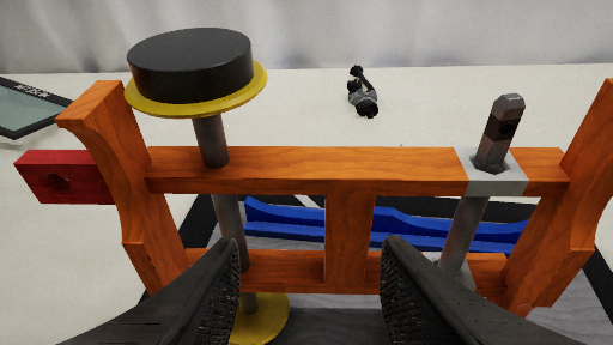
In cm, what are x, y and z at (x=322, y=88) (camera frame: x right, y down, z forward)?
(2.1, -11.0, 46.5)

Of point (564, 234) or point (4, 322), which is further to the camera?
point (4, 322)

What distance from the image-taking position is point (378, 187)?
0.126 m

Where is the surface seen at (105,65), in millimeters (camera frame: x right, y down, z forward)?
(-292, -156, 519)

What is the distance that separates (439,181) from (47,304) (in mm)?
256

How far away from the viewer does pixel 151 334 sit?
2.57 inches

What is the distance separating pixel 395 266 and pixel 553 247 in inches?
2.80

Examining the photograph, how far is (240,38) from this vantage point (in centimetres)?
11.0

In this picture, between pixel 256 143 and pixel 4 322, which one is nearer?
pixel 4 322

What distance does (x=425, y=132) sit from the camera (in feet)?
1.241

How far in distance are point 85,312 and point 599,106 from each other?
0.926 ft

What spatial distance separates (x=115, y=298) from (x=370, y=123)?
11.32 inches

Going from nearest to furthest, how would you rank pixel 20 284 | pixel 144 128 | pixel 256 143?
pixel 20 284 → pixel 256 143 → pixel 144 128

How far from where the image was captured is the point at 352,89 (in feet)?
1.398

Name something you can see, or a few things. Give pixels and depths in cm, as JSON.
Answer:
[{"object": "axle", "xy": [507, 103], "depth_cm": 11.2}, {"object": "carriage", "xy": [581, 187], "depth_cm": 11.6}]

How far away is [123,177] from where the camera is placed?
116 millimetres

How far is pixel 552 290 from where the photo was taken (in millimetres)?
136

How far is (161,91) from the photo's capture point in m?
0.097
